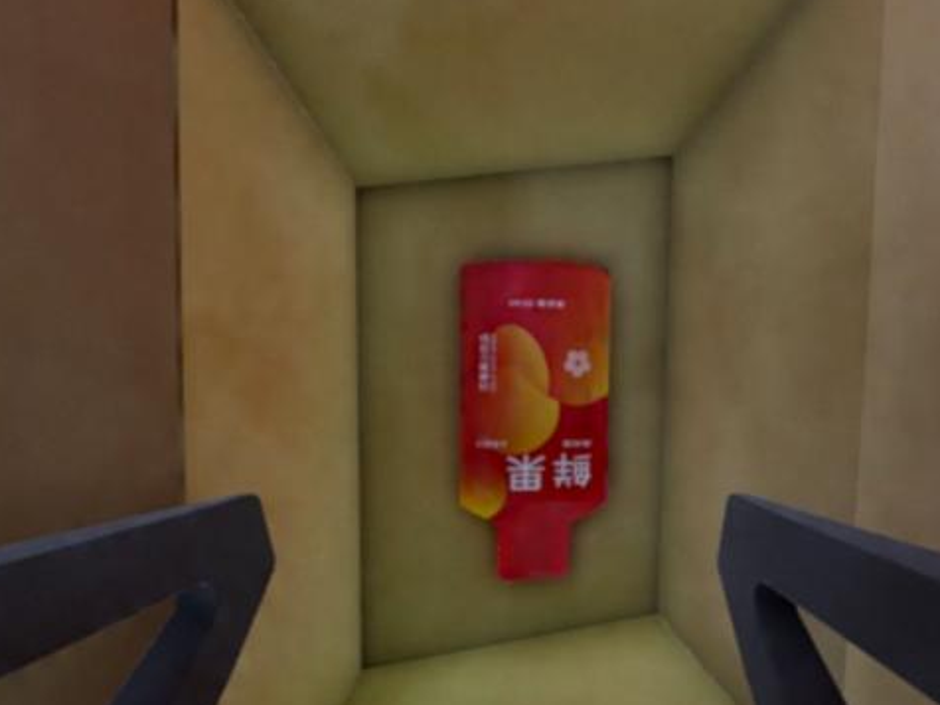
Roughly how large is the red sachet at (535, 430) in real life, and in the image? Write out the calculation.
Real size ≈ 14.1 cm
Edge pixels: (535, 261), (535, 578)
Size in pixels = 578 - 261 = 317 px
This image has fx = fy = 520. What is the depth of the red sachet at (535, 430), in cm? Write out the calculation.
Depth = focal length × real size / size in pixels = 520 × 14.1 / 317 = 23.1 cm
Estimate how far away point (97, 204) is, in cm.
9.3
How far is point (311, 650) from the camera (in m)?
0.18
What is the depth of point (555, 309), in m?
0.22
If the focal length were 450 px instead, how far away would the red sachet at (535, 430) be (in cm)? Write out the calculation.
Depth = focal length × real size / size in pixels = 450 × 14.1 / 317 = 20.0 cm
